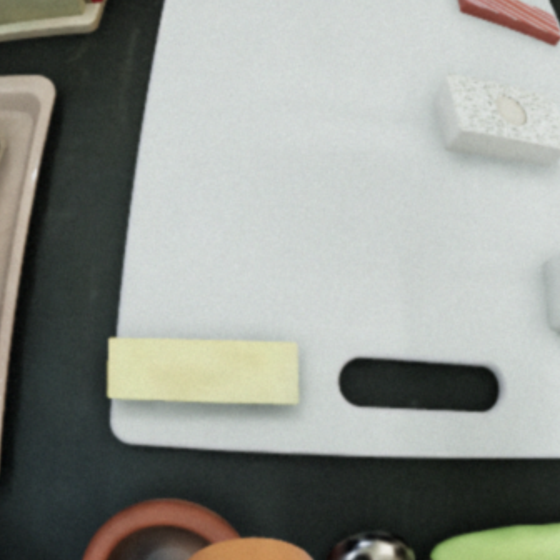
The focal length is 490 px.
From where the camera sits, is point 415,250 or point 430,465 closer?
point 430,465

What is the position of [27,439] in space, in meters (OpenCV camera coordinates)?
(-0.112, 0.068, 0.187)

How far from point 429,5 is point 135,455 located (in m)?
0.314

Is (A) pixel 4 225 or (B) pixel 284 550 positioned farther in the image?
(A) pixel 4 225

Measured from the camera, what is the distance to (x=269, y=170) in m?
0.229

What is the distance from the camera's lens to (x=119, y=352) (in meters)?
0.186

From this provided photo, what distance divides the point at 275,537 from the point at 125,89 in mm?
235

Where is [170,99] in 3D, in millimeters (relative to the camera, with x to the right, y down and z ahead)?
(-53, -94, 235)

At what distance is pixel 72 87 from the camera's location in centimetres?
24.0

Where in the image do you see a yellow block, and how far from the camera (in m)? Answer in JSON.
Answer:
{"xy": [129, 357], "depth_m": 0.185}

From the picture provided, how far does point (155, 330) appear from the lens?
0.661 ft

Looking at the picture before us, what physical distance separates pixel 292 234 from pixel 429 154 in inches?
3.46

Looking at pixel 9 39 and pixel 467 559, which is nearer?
pixel 467 559

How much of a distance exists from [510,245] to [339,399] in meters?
0.121

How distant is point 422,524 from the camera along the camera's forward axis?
0.197 metres

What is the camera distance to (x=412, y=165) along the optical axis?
0.784 ft

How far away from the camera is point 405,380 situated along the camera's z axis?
214mm

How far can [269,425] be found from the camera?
196 mm
